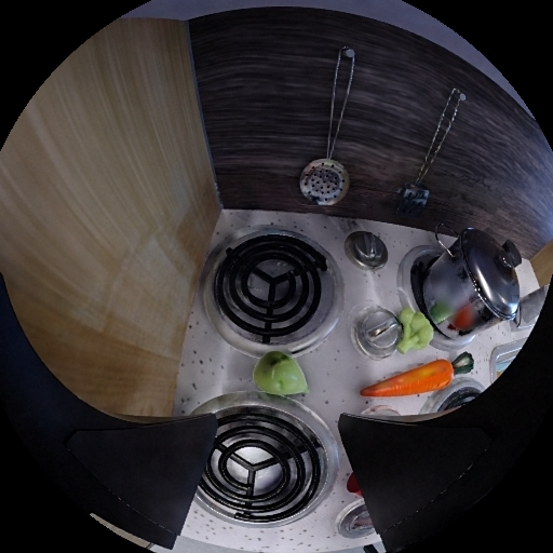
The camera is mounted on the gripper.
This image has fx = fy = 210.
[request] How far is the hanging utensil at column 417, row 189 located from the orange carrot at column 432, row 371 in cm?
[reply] 18.3 cm
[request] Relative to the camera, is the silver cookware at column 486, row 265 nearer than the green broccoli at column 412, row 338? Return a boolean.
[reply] True
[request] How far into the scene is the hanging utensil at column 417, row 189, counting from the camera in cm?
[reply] 17.8 cm
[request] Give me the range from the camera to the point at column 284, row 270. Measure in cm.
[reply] 20.2 cm
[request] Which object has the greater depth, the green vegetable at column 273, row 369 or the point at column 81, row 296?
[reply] The green vegetable at column 273, row 369
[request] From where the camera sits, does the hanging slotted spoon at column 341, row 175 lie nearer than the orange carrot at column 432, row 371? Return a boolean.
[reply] False
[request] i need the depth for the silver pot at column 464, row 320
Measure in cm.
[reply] 12.1 cm
